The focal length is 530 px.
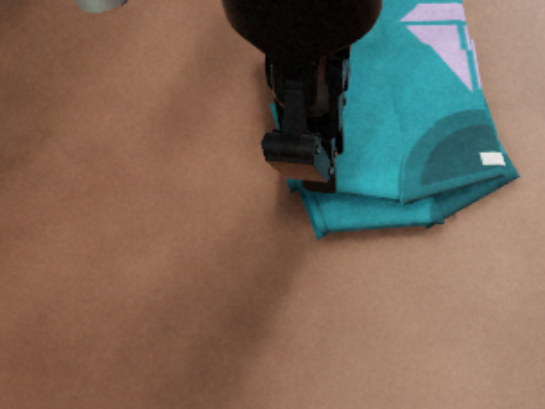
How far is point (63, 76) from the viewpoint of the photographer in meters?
0.506

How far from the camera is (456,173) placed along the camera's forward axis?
1.228 feet

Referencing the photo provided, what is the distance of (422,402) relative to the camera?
0.972 ft

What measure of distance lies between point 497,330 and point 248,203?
0.650 ft

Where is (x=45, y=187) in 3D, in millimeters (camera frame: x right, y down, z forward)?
(-153, -9, 437)

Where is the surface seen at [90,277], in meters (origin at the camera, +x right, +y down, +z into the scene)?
(-0.111, 0.050, 0.385)

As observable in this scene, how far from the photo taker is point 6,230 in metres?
0.417

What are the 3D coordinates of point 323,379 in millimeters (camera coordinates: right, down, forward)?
(33, 107, 316)

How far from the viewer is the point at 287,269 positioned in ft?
1.195

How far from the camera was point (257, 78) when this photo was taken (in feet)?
1.566

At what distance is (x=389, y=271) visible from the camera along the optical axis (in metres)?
0.350

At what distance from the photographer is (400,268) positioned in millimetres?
350

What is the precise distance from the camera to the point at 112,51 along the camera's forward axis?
0.518m
